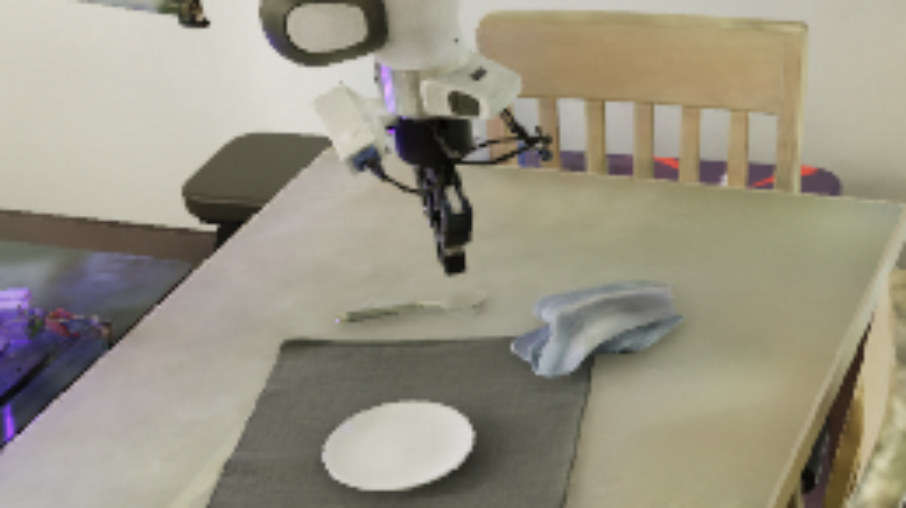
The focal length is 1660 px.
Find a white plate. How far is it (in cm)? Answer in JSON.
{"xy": [411, 436], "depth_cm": 158.0}
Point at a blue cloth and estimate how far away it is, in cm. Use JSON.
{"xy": [638, 317], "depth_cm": 170.3}
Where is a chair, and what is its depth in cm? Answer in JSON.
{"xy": [767, 75], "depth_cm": 200.1}
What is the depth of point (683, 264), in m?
1.833
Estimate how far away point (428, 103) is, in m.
1.518
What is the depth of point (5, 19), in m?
3.229
